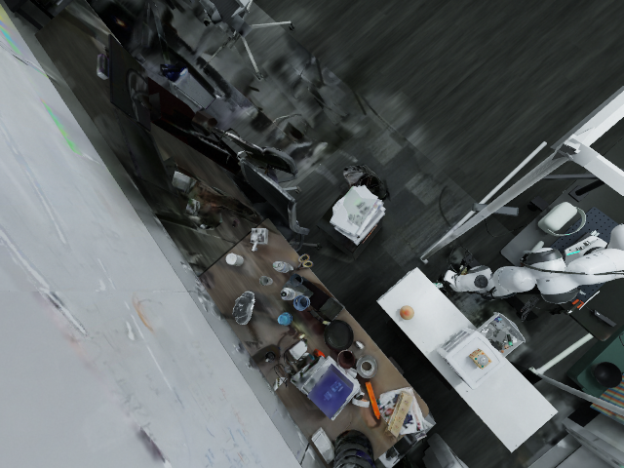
What's the depth of the sheet at pixel x=360, y=211 in this frame? Roughly is fine. -> Estimated at 1.9 meters.
Does the spot at x=429, y=263 appear deeper in the image than the white rounded box at pixel x=567, y=212? Answer yes or no. -> yes
Estimate the distance from the camera to the black frying pan at pixel x=335, y=336. Roughly is fine. -> Looks like 1.7 meters.
Figure out whether the spot at x=203, y=125 or the grey duct tape roll at pixel x=369, y=359 is nearer the camera. -> Going with the grey duct tape roll at pixel x=369, y=359.
I want to know how far the spot at x=351, y=379 is from the camera. Roughly is fine. -> It's roughly 1.5 meters from the lens.
